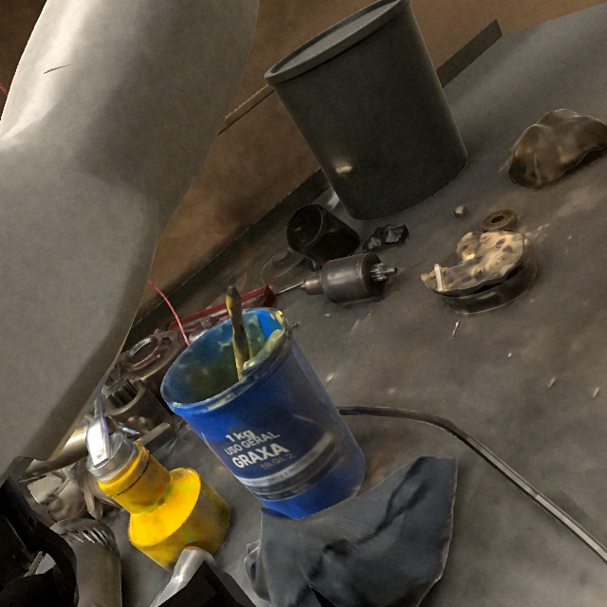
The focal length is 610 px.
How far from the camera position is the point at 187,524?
50.3 centimetres

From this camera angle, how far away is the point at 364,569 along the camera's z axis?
0.39m

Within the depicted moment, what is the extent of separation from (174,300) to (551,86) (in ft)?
2.36

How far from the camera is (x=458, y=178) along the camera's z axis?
900 millimetres

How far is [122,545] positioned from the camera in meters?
0.60

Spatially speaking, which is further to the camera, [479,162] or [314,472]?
[479,162]

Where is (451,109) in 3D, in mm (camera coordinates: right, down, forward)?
(288, -376, 1178)

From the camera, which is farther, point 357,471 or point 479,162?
point 479,162

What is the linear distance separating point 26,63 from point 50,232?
0.298ft

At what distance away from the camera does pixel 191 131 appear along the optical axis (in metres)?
0.30

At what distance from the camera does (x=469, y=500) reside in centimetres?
43.7

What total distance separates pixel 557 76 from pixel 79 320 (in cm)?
102.3

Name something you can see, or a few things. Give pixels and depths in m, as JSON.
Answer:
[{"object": "yellow oil can", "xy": [153, 505], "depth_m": 0.506}, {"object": "dark blue cloth", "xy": [376, 549], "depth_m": 0.404}, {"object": "small black cylinder", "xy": [323, 231], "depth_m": 0.822}, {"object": "dark bucket", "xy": [387, 126], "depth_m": 0.842}, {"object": "cable", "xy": [579, 533], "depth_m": 0.354}]

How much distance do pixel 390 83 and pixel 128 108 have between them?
2.026 ft

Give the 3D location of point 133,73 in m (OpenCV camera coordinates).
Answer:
(-0.077, -0.103, 0.273)

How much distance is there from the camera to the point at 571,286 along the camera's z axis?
56.9cm

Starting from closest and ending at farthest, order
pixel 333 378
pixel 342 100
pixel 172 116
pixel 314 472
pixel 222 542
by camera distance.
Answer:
pixel 172 116
pixel 314 472
pixel 222 542
pixel 333 378
pixel 342 100

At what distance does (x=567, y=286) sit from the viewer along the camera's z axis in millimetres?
572
